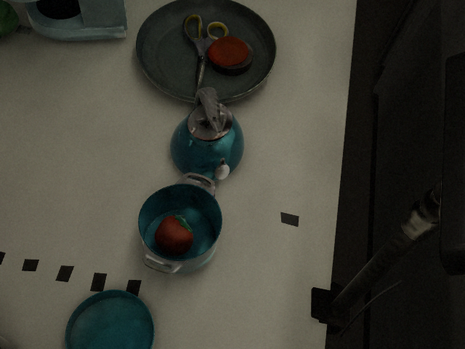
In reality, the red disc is 8.2 centimeters wide.
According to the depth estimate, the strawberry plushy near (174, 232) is 66.2 centimeters from the camera.
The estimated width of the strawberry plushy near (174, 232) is 5.3 centimeters.
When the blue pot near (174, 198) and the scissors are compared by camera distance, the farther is the scissors.
